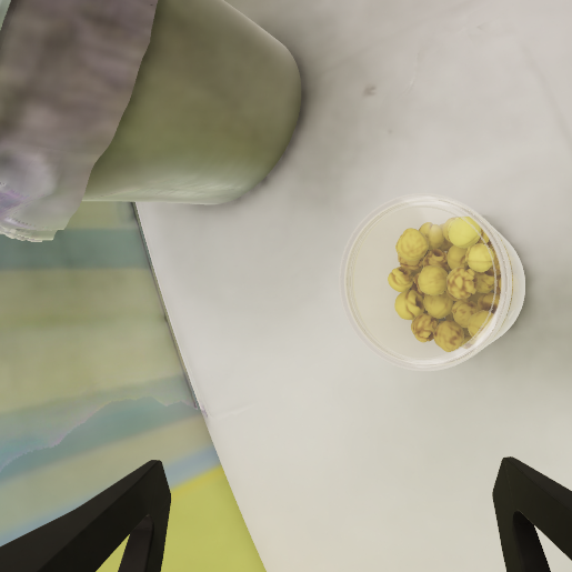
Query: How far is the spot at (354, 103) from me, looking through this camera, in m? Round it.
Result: I'd say 0.39 meters.
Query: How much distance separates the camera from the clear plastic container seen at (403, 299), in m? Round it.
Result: I'd estimate 0.25 meters.
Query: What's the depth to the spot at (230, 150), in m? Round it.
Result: Depth: 0.38 meters.
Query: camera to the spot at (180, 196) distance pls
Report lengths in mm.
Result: It's 408 millimeters away.
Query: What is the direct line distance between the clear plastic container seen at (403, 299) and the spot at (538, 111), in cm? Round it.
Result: roughly 21 centimeters
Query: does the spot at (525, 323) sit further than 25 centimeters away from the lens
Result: yep
